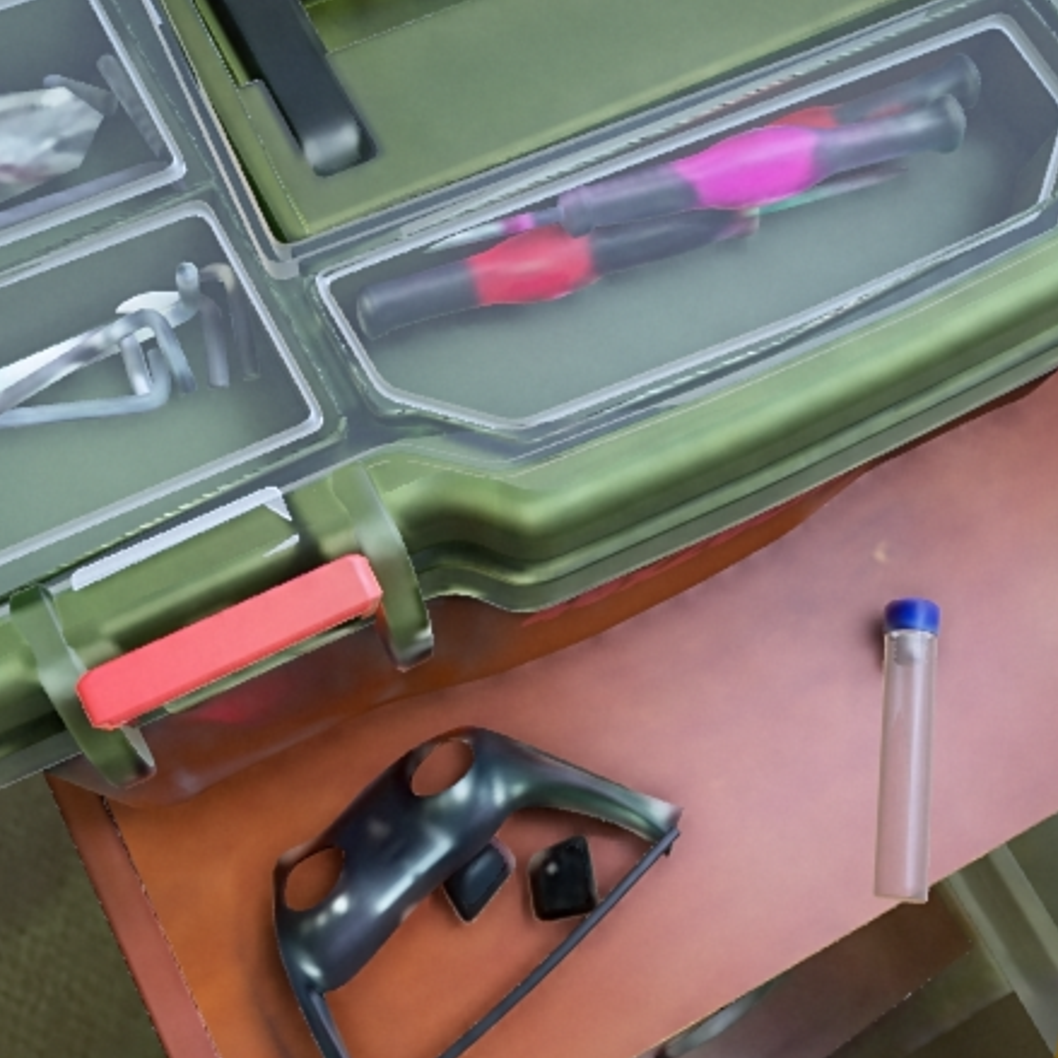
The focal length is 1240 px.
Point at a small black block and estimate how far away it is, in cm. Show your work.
Position in the image: (569, 888)
Edges: (554, 844), (567, 917)
Span in the image = √((567 - 554)² + (917 - 844)²) = 74 px
Real span ≈ 2.3 cm
Depth = focal length × real span / span in the image = 1240 × 2.3 / 74 = 38.5 cm
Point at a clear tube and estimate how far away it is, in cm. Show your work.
Position in the image: (900, 861)
Edges: (900, 901), (912, 629)
Span in the image = √((912 - 900)² + (901 - 629)²) = 272 px
Real span ≈ 9.0 cm
Depth = focal length × real span / span in the image = 1240 × 9.0 / 272 = 41.0 cm
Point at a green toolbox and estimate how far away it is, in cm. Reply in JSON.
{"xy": [126, 415], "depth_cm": 23.6}
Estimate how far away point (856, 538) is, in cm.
44.6
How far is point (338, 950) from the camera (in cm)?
37.5
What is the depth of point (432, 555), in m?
0.248
